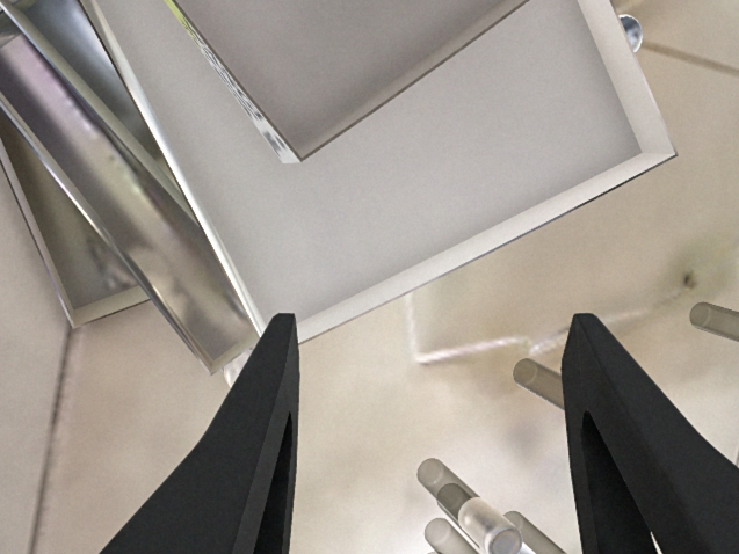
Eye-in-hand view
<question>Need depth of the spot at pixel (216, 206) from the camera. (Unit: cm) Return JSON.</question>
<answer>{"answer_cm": 28.1}</answer>
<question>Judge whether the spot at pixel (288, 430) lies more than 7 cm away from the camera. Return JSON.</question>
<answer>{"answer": true}</answer>
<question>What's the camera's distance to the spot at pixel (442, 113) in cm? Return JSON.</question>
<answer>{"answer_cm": 28.2}</answer>
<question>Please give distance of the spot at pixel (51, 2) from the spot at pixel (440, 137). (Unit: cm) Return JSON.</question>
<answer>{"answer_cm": 14.5}</answer>
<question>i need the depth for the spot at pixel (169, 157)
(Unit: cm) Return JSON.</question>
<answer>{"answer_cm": 26.0}</answer>
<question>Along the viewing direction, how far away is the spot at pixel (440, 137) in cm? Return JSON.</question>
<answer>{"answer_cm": 28.3}</answer>
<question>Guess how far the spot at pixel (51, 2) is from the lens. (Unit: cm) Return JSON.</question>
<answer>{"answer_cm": 29.1}</answer>
